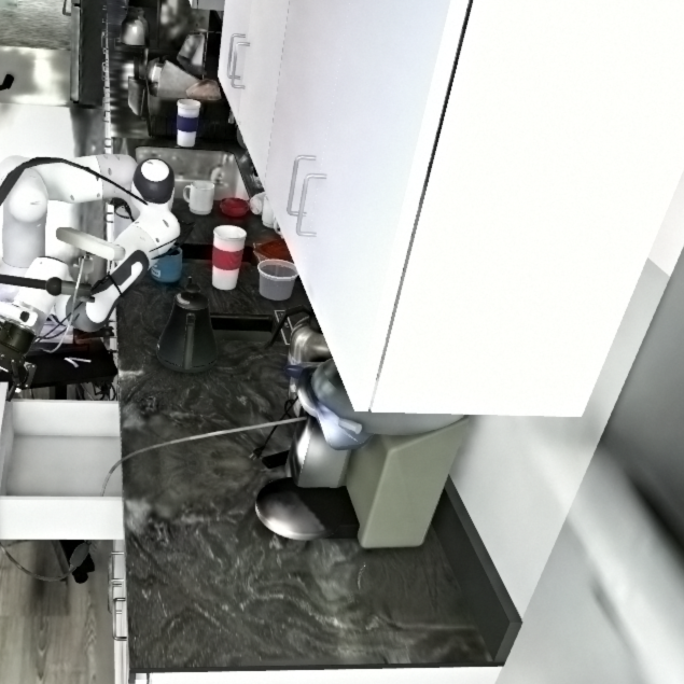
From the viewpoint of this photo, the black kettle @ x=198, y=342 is 2.07 m away.
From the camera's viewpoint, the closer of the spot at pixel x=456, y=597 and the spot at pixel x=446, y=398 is the spot at pixel x=446, y=398.
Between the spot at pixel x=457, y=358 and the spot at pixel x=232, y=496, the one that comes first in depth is the spot at pixel x=457, y=358.
